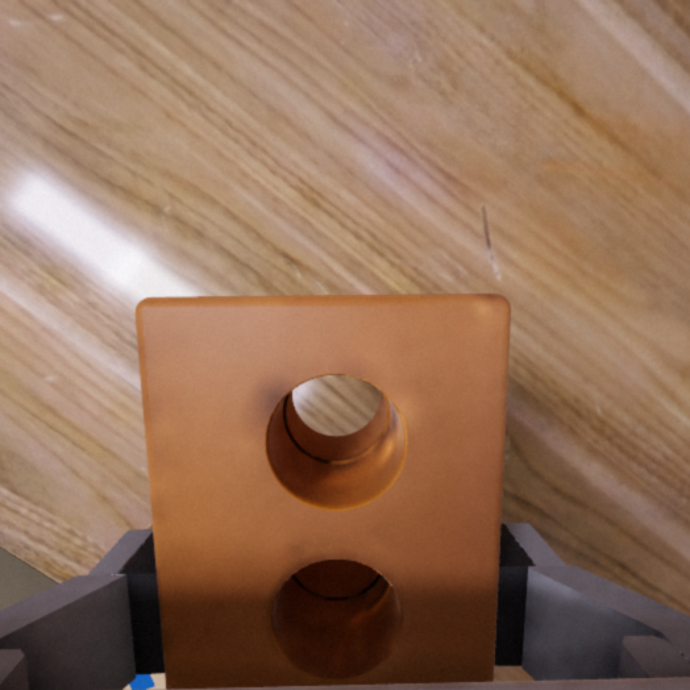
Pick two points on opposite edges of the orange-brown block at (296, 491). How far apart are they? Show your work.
Actual span ≈ 5.2 cm
Edges: (150, 493), (502, 489)
Span in pixels = √((502 - 150)² + (493 - 489)²) = 352 px
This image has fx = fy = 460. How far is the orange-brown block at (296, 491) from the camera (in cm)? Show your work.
Depth = focal length · actual span / span in pixels = 460 · 5.2 / 352 = 6.8 cm
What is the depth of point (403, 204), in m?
0.229
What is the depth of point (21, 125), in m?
0.212
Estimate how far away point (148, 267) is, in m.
0.224
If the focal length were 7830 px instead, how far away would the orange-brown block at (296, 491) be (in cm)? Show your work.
Depth = focal length · actual span / span in pixels = 7830 · 5.2 / 352 = 115.7 cm
